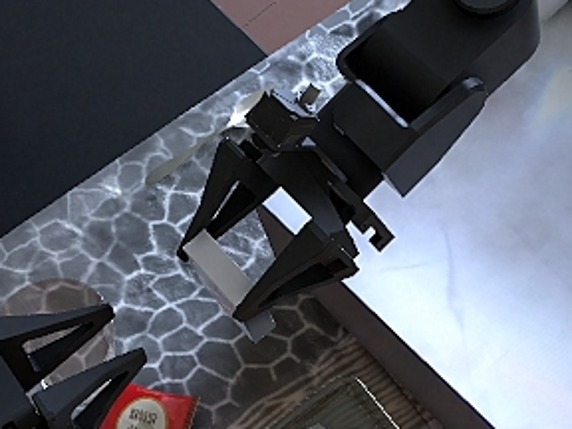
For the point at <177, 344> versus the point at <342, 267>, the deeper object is the point at <177, 344>.
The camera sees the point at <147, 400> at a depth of 101.2 cm.
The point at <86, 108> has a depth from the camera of 136.1 cm.
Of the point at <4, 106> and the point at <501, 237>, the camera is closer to the point at <501, 237>.
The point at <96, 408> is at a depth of 84.0 cm.
